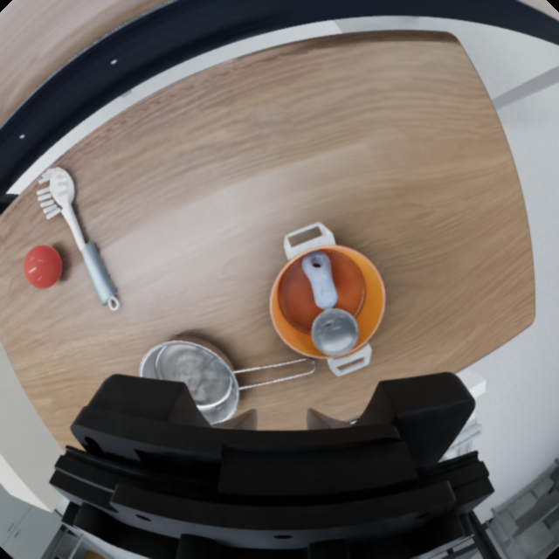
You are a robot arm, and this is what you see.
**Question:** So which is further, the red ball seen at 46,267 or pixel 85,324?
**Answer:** Pixel 85,324

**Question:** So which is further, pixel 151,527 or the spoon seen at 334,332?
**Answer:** The spoon seen at 334,332

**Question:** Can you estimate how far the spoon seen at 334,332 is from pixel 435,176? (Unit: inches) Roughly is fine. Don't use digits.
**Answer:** Seven inches

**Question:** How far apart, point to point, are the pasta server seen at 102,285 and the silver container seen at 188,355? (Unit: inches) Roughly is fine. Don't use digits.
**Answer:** Four inches

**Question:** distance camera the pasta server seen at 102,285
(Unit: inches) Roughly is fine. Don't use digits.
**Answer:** Eight inches

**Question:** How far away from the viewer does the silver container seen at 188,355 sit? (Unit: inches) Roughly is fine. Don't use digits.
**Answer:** Nine inches

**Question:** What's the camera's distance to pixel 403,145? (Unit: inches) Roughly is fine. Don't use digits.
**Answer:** Eight inches

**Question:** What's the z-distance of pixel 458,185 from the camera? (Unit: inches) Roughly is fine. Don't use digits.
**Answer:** Eight inches

